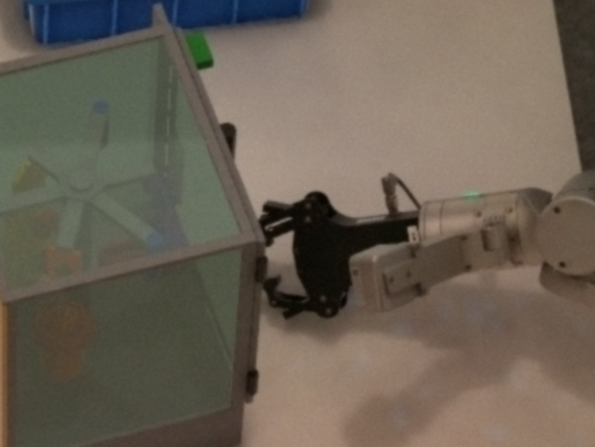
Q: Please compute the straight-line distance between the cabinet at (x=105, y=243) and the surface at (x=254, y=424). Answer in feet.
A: 0.9 ft
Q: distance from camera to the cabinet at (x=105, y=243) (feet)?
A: 10.1 ft
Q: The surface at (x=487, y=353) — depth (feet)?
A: 11.0 ft
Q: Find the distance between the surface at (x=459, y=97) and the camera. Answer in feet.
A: 11.5 ft
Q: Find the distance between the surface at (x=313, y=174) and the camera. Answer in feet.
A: 11.3 ft
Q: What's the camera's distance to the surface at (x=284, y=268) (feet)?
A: 11.1 ft
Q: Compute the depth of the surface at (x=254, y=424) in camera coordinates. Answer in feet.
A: 10.9 ft
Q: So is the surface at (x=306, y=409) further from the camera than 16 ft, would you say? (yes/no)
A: no
